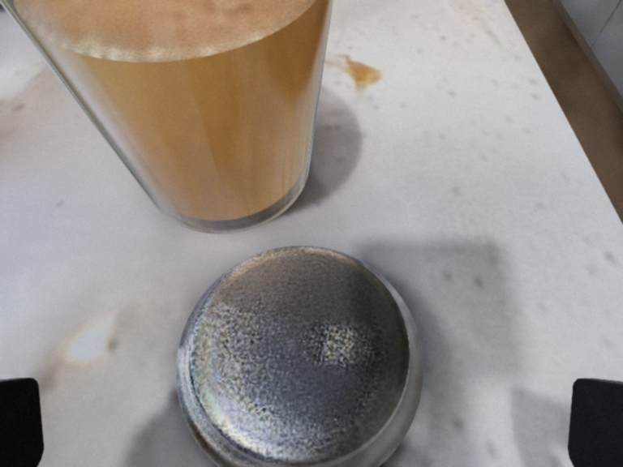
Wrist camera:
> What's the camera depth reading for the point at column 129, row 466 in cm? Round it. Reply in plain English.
Estimated at 11 centimeters.
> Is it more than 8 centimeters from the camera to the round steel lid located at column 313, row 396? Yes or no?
Yes.
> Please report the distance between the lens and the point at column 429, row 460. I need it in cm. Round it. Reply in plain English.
Roughly 11 centimeters from the viewpoint.
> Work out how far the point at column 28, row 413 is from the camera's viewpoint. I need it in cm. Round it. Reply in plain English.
The camera is 7 centimeters from the point at column 28, row 413.
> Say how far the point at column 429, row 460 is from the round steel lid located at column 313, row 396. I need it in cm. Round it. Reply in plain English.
About 4 centimeters.
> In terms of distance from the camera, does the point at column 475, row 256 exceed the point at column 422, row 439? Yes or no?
Yes.
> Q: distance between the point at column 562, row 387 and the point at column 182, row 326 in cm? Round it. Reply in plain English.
I get 11 centimeters.
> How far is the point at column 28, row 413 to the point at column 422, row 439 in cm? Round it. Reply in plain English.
approx 9 centimeters
